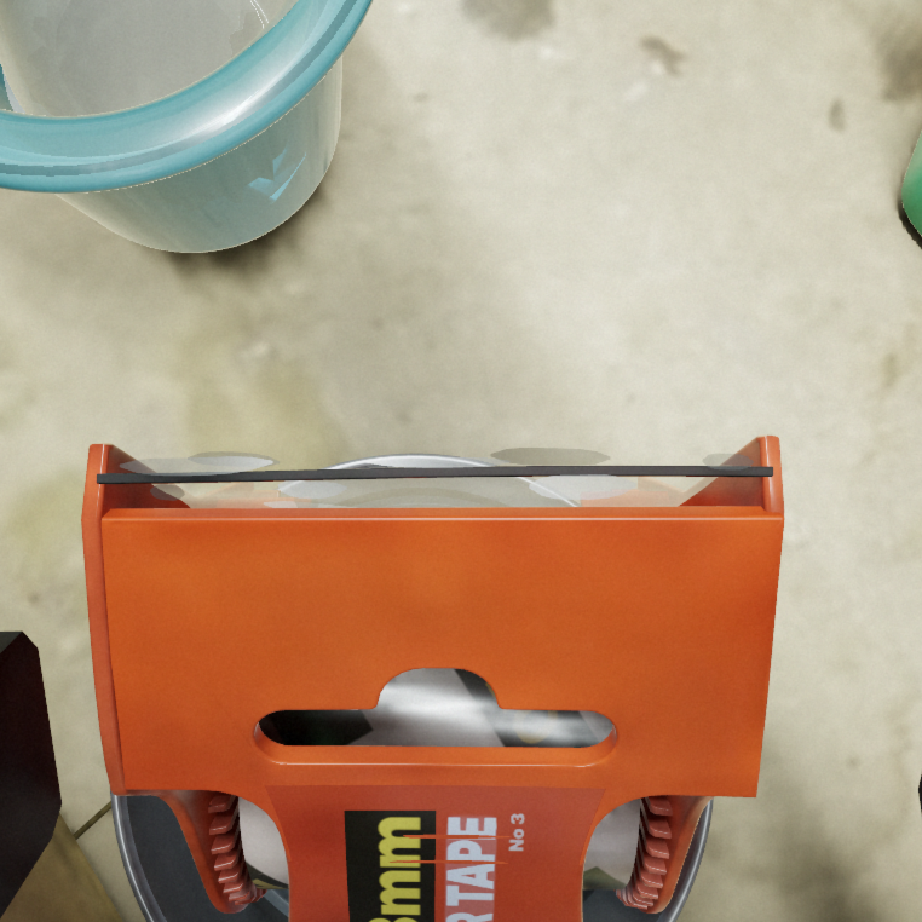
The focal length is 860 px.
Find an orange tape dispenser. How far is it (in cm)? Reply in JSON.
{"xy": [437, 709], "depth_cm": 10.6}
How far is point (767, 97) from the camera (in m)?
0.17
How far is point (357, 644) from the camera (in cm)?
7.1
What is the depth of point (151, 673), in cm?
7.2
